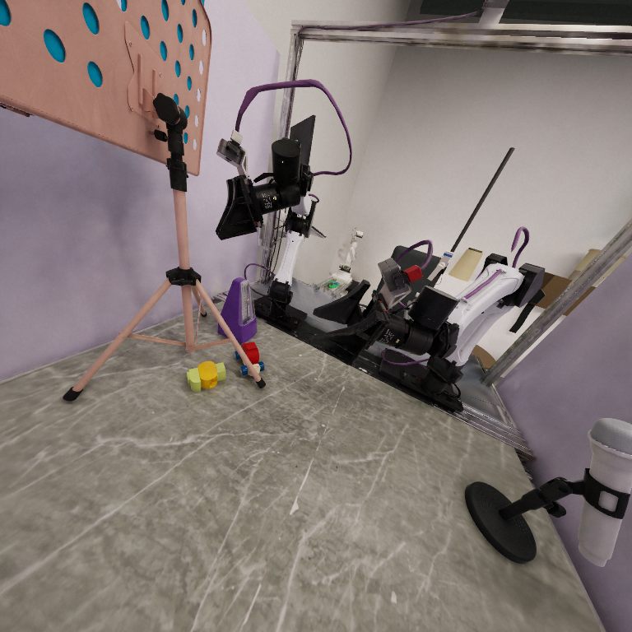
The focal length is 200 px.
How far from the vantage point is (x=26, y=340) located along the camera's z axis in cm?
42.7

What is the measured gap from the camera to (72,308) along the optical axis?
1.554ft

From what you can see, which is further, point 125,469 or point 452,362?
point 452,362

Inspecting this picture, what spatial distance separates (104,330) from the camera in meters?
0.552

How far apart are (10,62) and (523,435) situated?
115.7cm

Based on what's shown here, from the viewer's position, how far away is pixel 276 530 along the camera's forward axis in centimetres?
31.3

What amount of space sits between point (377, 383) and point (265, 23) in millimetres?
1321

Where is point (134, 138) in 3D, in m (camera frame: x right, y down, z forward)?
(-0.269, -0.263, 0.293)

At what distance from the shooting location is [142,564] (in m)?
0.257

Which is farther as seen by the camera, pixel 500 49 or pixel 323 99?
pixel 323 99

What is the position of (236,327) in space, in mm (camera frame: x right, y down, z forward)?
(-253, 35, 627)

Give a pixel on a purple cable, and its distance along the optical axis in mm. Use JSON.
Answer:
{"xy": [409, 22], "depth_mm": 540}

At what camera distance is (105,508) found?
0.288m

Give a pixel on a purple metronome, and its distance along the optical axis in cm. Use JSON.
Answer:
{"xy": [239, 332], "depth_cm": 63.2}

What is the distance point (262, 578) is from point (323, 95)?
1.895 meters

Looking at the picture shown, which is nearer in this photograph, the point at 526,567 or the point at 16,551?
the point at 16,551

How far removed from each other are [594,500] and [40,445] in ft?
2.857

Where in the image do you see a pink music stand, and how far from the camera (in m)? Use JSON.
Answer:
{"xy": [140, 68], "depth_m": 0.267}

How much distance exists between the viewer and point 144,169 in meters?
0.492

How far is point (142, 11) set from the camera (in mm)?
253
